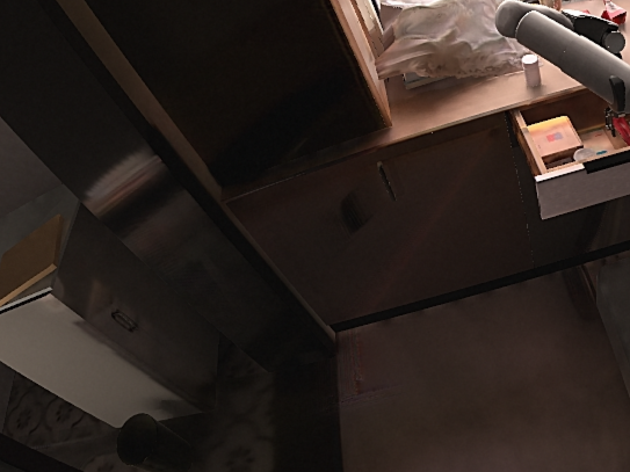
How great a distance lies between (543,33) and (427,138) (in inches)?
22.10

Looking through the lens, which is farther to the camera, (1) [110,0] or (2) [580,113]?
(2) [580,113]

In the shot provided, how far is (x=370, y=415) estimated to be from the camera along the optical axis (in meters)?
2.018

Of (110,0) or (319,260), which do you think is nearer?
(110,0)

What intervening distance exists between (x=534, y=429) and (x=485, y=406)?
0.206m

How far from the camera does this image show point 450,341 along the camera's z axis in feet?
6.777

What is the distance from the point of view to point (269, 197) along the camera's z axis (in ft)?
5.515

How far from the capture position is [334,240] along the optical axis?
184.2 cm

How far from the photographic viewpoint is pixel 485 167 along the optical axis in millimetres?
1595

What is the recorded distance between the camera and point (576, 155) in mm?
1264

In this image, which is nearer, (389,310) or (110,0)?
(110,0)

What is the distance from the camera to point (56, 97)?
4.078 feet

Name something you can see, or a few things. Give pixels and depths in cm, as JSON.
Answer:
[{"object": "brown board", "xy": [44, 239], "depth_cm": 179.7}]

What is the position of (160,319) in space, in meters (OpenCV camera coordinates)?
(-0.650, 0.342, 2.188)

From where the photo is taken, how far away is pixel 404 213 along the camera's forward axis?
1749 mm

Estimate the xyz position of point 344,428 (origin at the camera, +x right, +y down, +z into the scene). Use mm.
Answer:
(104, 756, 2032)

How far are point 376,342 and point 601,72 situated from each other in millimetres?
1542

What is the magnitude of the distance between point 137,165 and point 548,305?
157.2 centimetres
